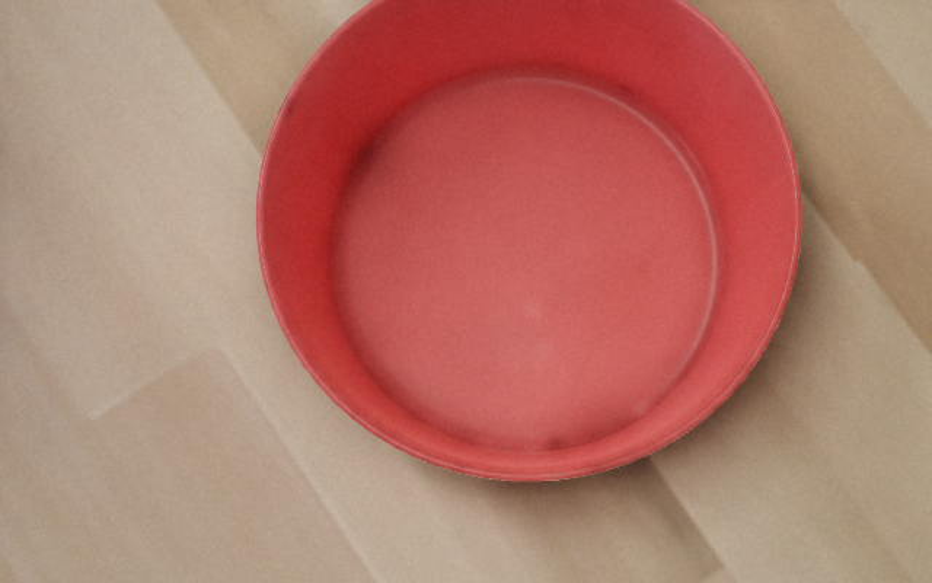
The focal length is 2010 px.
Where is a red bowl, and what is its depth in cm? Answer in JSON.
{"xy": [610, 190], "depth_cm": 48.0}
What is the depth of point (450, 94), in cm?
48.7
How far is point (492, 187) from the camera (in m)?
0.48
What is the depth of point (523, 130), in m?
0.48
